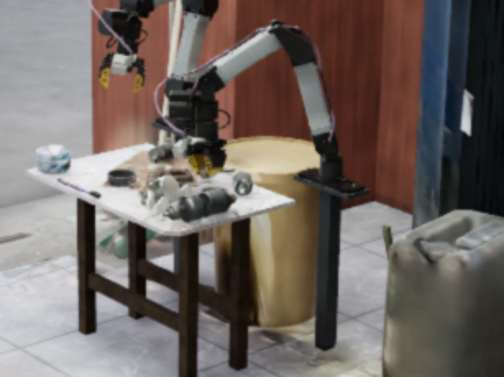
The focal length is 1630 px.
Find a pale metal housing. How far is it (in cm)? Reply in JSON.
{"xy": [168, 195], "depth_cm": 405.7}
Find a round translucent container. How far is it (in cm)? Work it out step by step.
Position in the image: (46, 158)
Opposite edges: (36, 160), (70, 160)
Apparent size = 70 - 36 = 34 px
Physical size ≈ 8.9 cm
Depth = focal length * physical size / apparent size = 1630 * 8.9 / 34 = 426.7 cm
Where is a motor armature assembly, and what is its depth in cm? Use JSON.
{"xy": [220, 199], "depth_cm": 404.4}
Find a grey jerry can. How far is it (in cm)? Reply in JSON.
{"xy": [437, 333], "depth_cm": 374.0}
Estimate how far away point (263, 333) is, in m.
4.558
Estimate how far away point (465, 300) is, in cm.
368.9
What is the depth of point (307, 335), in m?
4.564
